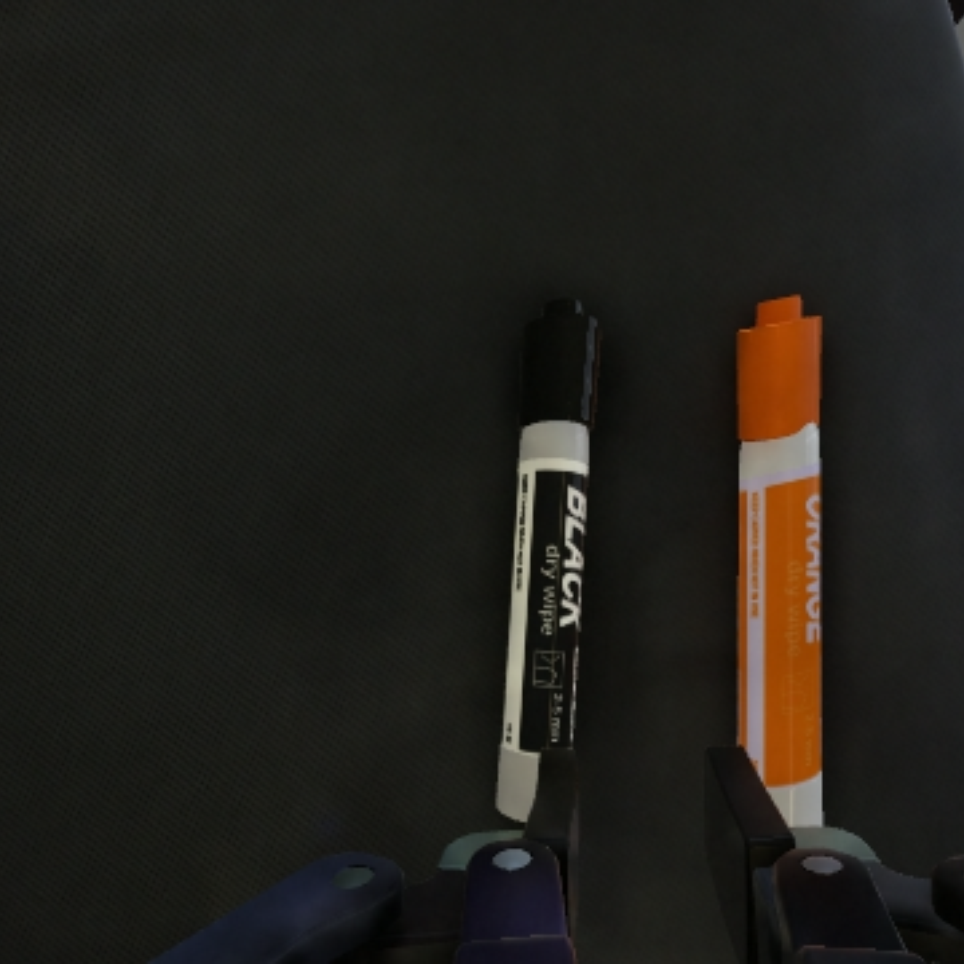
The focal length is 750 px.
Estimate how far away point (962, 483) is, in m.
0.190
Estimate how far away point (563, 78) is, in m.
0.173
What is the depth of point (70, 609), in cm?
18.2
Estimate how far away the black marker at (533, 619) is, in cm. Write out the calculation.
Real span ≈ 1.7 cm
Edges: (509, 618), (578, 623)
Span in pixels = √((578 − 509)² + (623 − 618)²) = 69 px
Distance = focal length × real span ÷ span in pixels = 750 × 1.7 ÷ 69 = 18.5 cm
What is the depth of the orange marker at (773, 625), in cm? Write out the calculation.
Real span ≈ 1.8 cm
Edges: (739, 625), (819, 625)
Span in pixels = 819 − 739 = 80 px
Distance = focal length × real span ÷ span in pixels = 750 × 1.8 ÷ 80 = 16.9 cm
